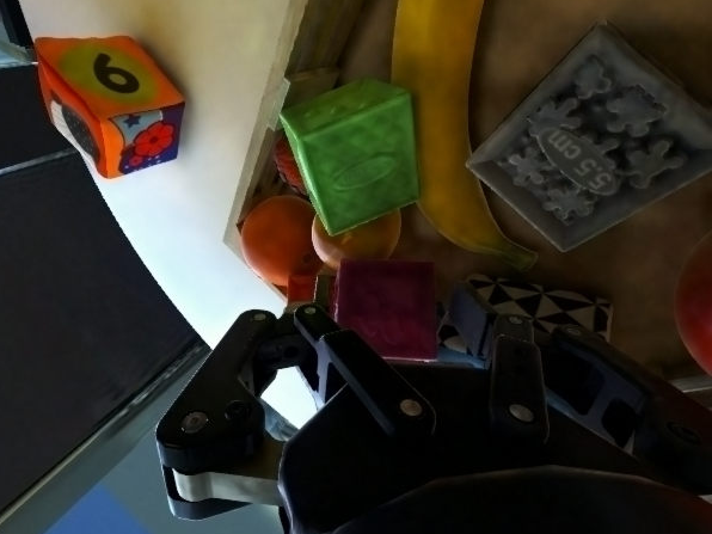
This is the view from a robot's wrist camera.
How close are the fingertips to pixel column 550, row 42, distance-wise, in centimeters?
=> 13.1 cm.
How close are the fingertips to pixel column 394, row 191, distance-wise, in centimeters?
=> 5.2 cm.
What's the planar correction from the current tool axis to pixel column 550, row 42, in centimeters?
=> Right 6.3 cm, then up 11.4 cm.
